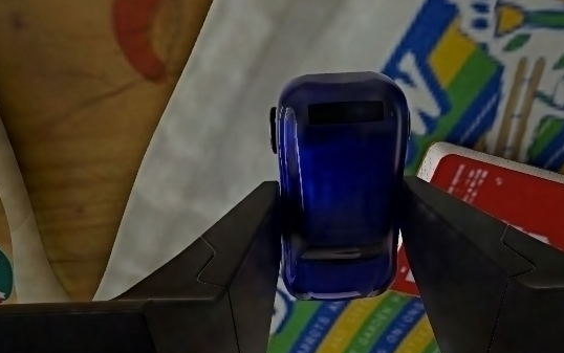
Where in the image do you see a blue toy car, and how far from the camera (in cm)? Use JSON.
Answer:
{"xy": [322, 141], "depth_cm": 8.6}

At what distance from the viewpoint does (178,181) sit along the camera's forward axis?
0.182m

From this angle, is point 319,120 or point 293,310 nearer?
point 319,120

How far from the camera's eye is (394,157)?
0.089m

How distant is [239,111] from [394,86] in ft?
0.299

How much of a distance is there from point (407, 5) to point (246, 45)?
6.0 centimetres

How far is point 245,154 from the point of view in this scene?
17.8 centimetres

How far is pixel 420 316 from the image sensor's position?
218 mm

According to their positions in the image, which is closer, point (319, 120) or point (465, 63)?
point (319, 120)

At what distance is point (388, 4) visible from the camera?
0.497ft

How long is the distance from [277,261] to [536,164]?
0.139 metres

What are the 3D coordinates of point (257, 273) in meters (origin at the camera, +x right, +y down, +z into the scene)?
(-0.005, 0.019, 0.078)

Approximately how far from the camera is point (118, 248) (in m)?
0.192

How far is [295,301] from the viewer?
21.8cm

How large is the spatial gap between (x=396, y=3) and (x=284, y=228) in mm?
98

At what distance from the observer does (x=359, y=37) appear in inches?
6.18

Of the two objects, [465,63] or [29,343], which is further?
[465,63]

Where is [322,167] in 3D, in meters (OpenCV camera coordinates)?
(0.009, -0.002, 0.088)
